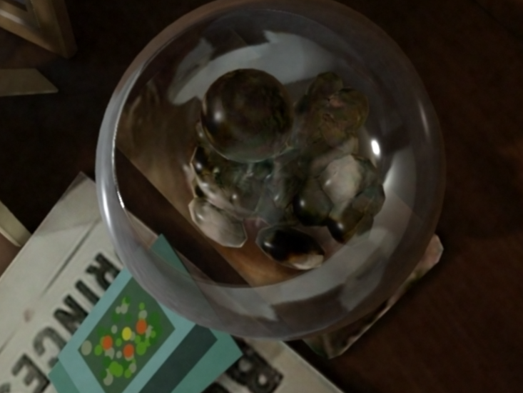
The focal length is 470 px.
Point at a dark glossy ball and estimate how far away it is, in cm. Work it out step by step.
Location: (250, 98)
Endpoints: (200, 115), (294, 115)
Size in pixels = 294 − 200 = 94 px
True size ≈ 4.9 cm
Distance = focal length × true size ÷ size in pixels = 470 × 4.9 ÷ 94 = 24.5 cm
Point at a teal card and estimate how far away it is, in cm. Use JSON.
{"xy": [103, 390], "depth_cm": 27.9}
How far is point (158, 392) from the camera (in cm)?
27.3
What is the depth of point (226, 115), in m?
0.234
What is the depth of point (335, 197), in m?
0.254
